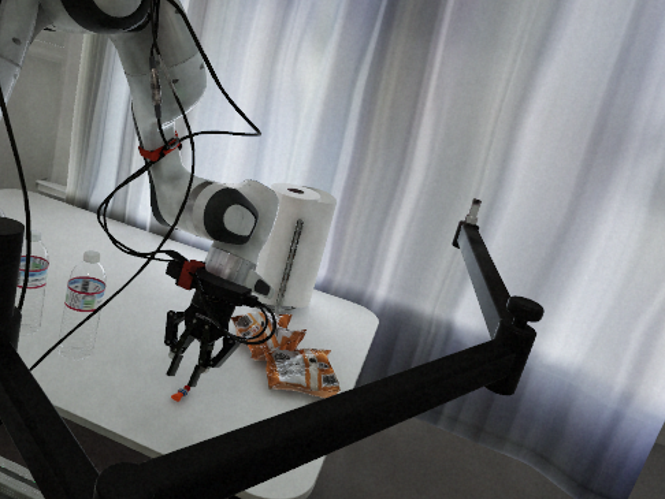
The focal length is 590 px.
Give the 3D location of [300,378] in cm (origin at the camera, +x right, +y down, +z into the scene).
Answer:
(-6.3, 24.0, 112.2)

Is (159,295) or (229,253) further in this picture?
(159,295)

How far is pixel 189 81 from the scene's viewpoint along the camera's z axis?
777 millimetres

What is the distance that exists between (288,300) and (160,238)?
0.483 m

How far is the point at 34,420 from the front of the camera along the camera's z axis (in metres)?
0.306

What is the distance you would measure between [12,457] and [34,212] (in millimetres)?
755

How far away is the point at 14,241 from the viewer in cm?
34.7

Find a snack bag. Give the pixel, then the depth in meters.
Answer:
(309, 373), 1.131 meters

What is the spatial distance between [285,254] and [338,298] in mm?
284

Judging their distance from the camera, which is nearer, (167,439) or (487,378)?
(487,378)

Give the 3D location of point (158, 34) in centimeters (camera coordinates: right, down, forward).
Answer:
(-22.5, -27.7, 72.5)

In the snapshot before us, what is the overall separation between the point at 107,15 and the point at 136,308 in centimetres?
75.9

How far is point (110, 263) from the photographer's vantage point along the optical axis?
1.419m

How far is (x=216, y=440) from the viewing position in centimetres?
28.8

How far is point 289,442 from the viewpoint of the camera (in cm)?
30.5

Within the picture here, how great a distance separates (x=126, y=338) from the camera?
112.4 centimetres

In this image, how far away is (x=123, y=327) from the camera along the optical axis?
3.801 ft

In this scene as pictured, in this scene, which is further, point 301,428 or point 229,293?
point 229,293
